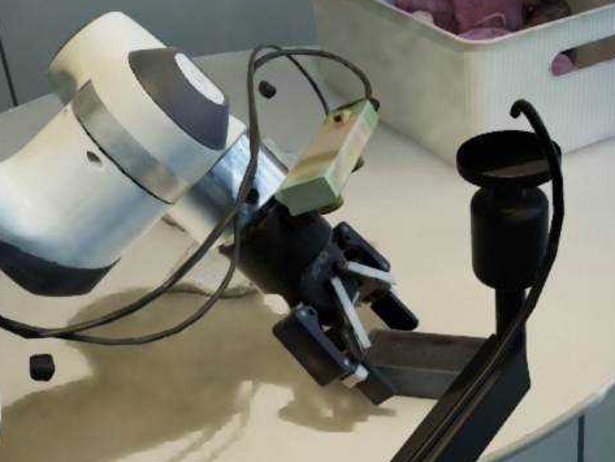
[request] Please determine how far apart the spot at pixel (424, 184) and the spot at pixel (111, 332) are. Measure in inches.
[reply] 14.7 inches.
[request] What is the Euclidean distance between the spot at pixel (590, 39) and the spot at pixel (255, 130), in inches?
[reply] 18.8 inches.
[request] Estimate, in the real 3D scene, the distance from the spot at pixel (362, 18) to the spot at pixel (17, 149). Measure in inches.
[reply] 17.6 inches.
